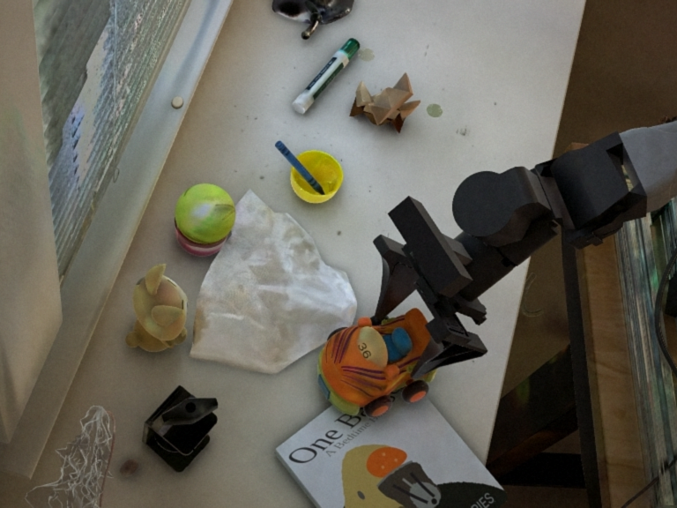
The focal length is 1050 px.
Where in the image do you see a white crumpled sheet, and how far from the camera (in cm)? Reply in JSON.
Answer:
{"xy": [285, 272], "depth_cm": 110.3}

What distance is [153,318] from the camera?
96.5 centimetres

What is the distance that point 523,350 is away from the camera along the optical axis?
2.349 metres

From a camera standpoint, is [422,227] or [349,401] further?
[349,401]

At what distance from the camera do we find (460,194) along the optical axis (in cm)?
89.6

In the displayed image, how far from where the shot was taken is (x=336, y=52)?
4.071ft

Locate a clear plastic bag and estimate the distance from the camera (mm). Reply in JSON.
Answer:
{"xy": [72, 494], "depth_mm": 895}

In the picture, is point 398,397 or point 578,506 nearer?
point 398,397

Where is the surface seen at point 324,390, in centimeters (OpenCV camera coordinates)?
(-1.4, 13.7, 105.2)

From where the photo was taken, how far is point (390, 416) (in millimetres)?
1066

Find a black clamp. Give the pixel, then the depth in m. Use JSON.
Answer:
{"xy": [189, 415], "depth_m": 0.912}

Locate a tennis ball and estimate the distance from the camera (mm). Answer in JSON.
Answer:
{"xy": [212, 217], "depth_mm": 1046}

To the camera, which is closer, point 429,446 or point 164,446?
point 164,446

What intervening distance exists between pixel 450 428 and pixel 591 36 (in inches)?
76.33

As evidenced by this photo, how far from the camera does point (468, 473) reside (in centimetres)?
105.8

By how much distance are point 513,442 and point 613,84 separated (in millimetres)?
1302

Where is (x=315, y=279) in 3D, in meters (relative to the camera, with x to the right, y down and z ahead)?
(-0.025, 0.027, 1.117)

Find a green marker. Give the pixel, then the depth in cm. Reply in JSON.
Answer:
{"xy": [333, 70], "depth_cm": 122.6}

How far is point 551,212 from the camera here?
0.899 metres

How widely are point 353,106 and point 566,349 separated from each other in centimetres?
56.9

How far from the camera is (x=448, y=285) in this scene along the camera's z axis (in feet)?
2.886

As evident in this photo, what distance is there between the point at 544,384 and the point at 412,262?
0.747m

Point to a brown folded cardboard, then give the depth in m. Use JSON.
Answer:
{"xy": [387, 106], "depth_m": 1.166}
